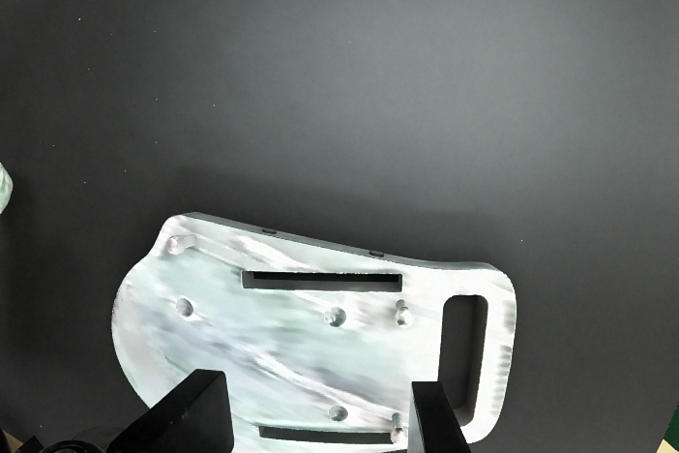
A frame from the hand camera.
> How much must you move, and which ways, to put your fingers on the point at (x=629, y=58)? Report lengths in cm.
right: 21.4, up: 17.3, forward: 13.9
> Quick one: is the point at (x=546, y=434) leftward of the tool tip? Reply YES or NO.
NO
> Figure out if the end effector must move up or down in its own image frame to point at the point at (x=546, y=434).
down
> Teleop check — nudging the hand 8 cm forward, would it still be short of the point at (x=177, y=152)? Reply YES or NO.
YES
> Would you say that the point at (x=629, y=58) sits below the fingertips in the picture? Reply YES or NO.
NO
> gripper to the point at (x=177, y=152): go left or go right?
left
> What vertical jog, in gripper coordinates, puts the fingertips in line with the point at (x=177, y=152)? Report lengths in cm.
up: 9.1
